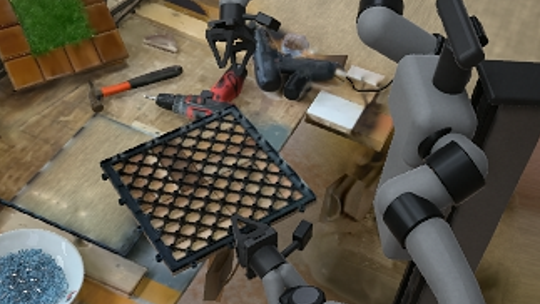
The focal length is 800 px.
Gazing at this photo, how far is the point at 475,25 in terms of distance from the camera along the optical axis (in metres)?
1.34

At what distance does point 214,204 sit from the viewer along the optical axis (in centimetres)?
154.5

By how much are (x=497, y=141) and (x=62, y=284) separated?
850 millimetres

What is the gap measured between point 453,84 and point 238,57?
82.6 cm

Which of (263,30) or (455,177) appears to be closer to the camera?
(455,177)

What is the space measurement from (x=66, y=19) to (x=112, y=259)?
0.68m

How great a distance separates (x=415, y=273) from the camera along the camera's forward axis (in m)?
1.81

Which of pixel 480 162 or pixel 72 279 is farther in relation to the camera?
pixel 72 279

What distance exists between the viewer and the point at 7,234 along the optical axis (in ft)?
5.14

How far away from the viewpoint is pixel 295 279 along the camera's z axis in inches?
55.90

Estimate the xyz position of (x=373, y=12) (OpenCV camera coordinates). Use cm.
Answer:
(19.4, -26.2, 149.8)

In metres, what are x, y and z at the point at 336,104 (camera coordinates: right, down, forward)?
(0.169, -0.120, 2.023)

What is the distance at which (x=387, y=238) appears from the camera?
162.5 cm

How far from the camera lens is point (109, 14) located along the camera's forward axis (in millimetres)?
2026

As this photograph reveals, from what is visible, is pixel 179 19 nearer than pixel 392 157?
No

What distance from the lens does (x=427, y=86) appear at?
1.42 metres

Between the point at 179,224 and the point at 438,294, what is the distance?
50.8 centimetres
